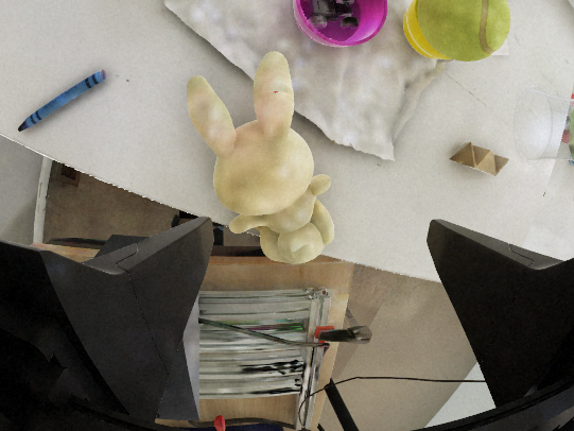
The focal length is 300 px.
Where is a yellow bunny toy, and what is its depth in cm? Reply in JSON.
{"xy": [294, 218], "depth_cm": 17.5}
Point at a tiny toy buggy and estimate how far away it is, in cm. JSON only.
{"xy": [323, 16], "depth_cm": 16.5}
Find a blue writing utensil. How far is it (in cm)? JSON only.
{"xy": [99, 76], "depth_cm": 15.1}
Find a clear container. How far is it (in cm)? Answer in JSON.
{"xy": [537, 140], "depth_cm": 25.4}
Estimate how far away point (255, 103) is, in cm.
14.9
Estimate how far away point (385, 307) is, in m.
1.675
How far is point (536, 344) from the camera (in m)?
0.050
